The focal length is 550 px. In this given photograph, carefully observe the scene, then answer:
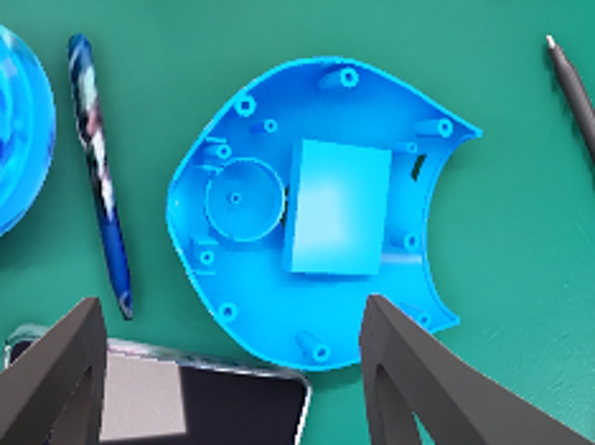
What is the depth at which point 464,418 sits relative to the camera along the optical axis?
0.220 feet

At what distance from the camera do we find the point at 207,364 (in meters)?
0.27

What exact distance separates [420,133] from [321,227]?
6.6 centimetres

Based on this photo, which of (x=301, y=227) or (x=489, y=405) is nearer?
(x=489, y=405)

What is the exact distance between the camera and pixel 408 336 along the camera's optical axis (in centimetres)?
9.1

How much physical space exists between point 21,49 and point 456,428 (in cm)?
20.9

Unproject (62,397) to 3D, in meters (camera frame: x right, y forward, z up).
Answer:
(-0.037, 0.079, -0.028)

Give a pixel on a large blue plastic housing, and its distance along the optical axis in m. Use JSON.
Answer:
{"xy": [336, 260], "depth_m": 0.265}

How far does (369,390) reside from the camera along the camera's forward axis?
0.11 m

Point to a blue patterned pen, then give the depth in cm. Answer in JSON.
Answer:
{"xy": [85, 113], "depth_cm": 24.0}

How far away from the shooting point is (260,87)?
0.23 m

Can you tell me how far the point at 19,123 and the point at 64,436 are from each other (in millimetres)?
142

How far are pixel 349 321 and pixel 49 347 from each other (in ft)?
0.65

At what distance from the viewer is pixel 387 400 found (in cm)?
10.3

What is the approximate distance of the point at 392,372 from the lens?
0.312ft

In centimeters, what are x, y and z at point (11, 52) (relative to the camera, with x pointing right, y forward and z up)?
(-11.1, 18.8, 6.9)

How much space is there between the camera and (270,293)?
10.45 inches
